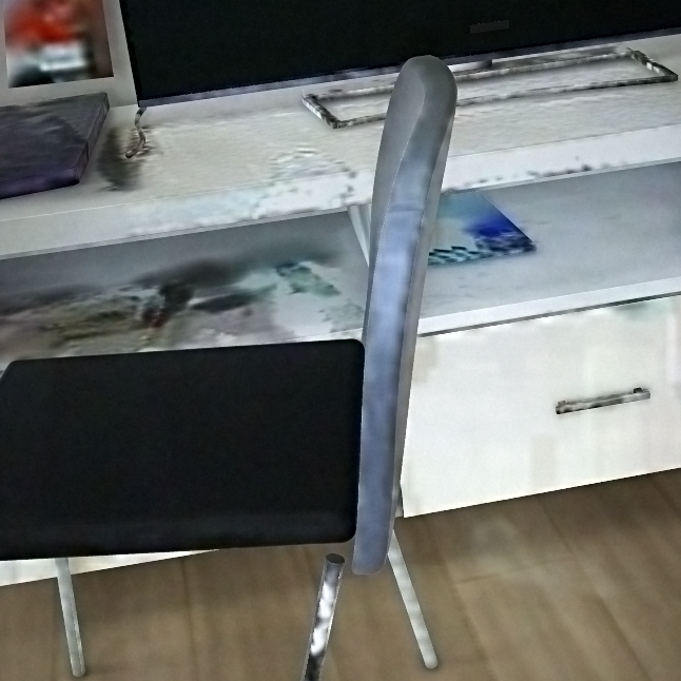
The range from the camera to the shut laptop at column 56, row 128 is 150cm.
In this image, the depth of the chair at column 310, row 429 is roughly 108cm.
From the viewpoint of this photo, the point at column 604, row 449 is 156cm away.
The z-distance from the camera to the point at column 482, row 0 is 151cm.
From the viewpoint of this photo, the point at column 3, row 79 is 168cm away.
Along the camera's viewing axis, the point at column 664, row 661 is 142cm out.
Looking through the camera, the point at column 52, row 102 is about 161cm away.
